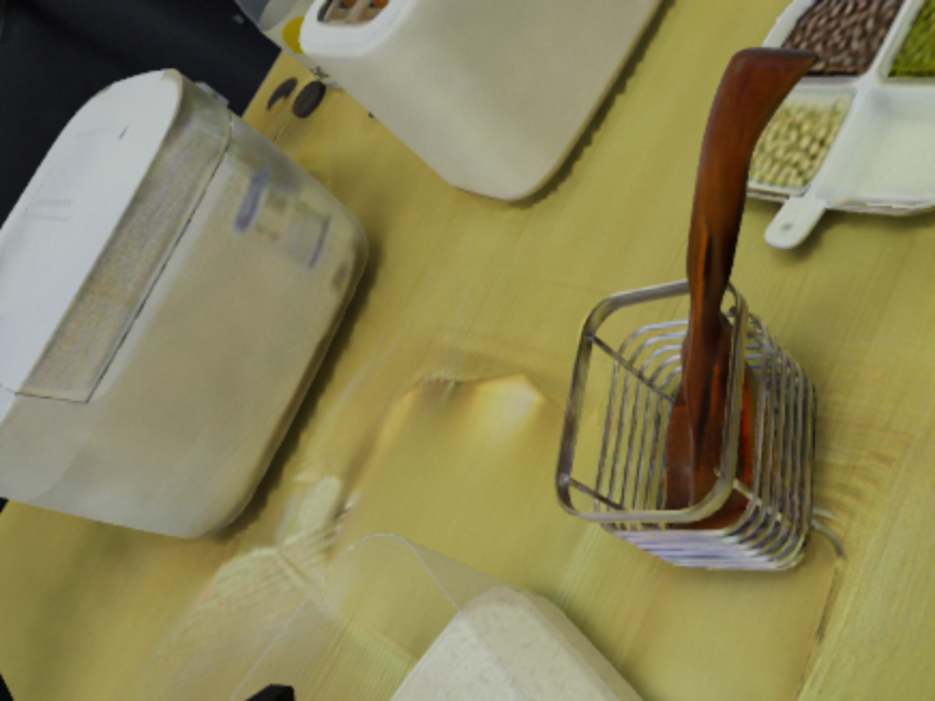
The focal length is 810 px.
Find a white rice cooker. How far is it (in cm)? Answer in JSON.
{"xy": [129, 363], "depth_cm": 49.9}
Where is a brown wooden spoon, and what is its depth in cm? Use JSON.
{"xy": [755, 86], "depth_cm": 23.1}
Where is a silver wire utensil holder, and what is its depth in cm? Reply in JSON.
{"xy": [781, 528], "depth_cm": 32.1}
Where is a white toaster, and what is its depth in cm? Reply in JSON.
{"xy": [498, 121], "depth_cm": 50.9}
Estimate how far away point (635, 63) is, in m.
0.572
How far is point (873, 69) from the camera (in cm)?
42.3
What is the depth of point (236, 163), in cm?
53.5
